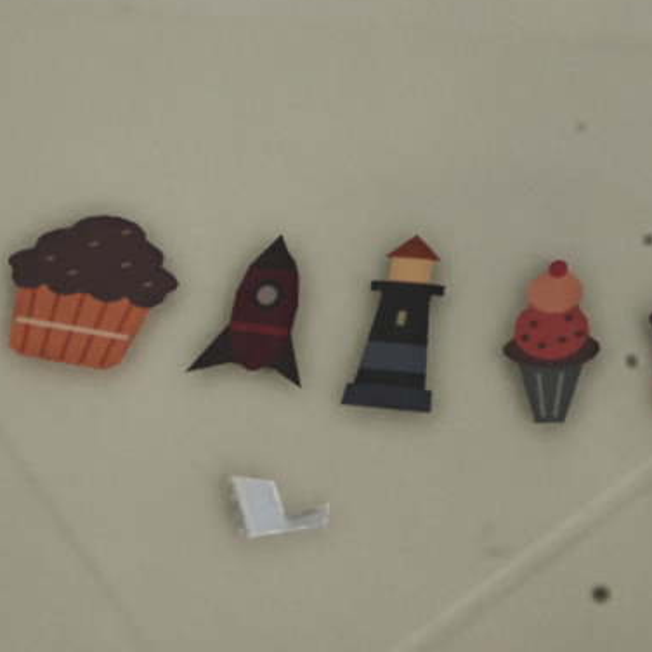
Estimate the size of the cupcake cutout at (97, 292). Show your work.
Real size ~ 4.5 cm
Endpoints: (17, 292), (171, 292)
Apparent size = 171 - 17 = 154 px
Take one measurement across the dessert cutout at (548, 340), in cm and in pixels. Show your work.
Real size ~ 2.2 cm
Endpoints: (515, 327), (590, 358)
Apparent size = sqrt((590 - 515)**2 + (358 - 327)**2) = 81 px
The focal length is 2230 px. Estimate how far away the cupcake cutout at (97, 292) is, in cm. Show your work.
Distance from the camera = focal length * real size / apparent size = 2230 * 4.5 / 154 = 65.2 cm
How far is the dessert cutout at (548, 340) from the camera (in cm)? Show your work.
Distance from the camera = focal length * real size / apparent size = 2230 * 2.2 / 81 = 60.6 cm
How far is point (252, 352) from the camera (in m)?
0.624
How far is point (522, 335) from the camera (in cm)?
61.2
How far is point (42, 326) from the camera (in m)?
0.639
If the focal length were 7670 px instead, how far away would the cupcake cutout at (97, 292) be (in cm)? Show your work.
Distance from the camera = focal length * real size / apparent size = 7670 * 4.5 / 154 = 224.1 cm
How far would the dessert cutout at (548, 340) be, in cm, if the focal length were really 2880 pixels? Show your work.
Distance from the camera = focal length * real size / apparent size = 2880 * 2.2 / 81 = 78.2 cm
